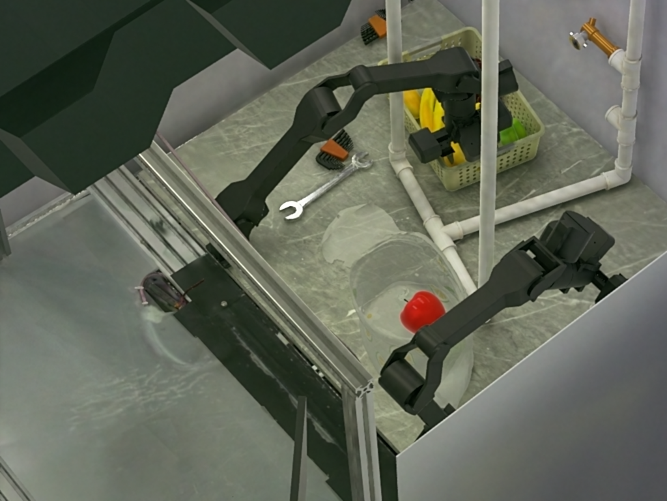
depth to the spot at pixel (x=159, y=218) ... 14 feet
closer one (the spot at pixel (x=484, y=306), the spot at pixel (x=176, y=279)) ... the spot at pixel (x=484, y=306)
estimated depth of the silver wrench at (x=335, y=179) ... 14 feet
estimated depth of the spot at pixel (x=226, y=284) ... 14 feet
depth to the spot at pixel (x=275, y=247) ... 14 feet
